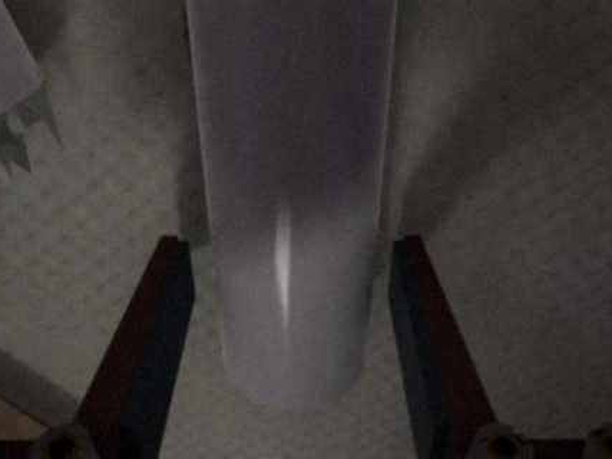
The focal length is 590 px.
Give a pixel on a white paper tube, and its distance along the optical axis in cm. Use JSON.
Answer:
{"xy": [316, 131], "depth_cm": 10.9}

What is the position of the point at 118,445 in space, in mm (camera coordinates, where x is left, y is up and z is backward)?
(34, -39, -106)

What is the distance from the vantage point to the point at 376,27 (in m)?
0.105

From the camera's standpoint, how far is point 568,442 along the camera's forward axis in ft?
0.336

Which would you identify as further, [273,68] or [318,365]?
[318,365]

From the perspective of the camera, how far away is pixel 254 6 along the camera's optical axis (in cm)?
9.7

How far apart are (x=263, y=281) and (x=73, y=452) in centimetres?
5.0

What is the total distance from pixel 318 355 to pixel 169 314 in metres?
0.036

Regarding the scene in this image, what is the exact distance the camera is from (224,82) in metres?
0.107

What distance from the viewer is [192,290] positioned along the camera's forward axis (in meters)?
0.161

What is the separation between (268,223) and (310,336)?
32mm

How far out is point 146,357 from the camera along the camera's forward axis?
120 millimetres

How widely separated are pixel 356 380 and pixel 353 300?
30 millimetres

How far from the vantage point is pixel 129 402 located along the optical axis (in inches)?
4.36

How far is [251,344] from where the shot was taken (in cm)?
14.2

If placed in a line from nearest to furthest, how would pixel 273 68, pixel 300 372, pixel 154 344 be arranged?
pixel 273 68, pixel 154 344, pixel 300 372

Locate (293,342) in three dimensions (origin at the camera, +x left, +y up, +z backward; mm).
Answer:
(3, -26, -137)

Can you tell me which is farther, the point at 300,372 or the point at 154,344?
the point at 300,372
